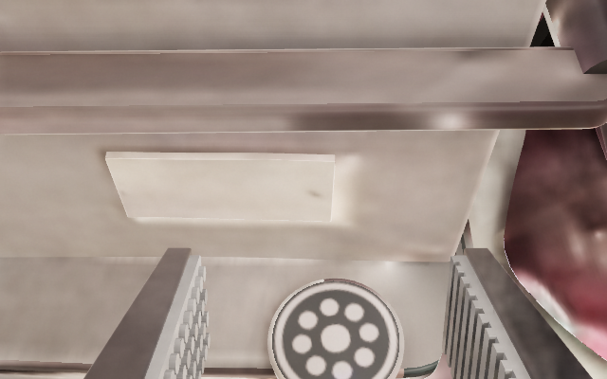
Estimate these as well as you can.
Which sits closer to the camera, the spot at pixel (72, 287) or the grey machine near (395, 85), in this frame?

The grey machine near (395, 85).

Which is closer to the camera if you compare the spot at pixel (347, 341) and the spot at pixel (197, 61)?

The spot at pixel (197, 61).

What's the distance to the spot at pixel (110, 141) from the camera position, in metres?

0.146 m.

